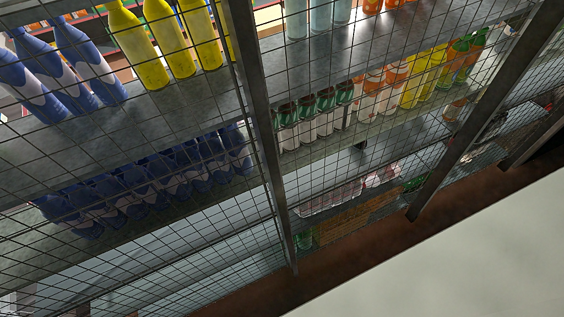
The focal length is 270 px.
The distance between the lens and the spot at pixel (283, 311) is 1.682 m.
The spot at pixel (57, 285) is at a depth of 1.018 m.
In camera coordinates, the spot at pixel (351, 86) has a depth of 0.816 m.
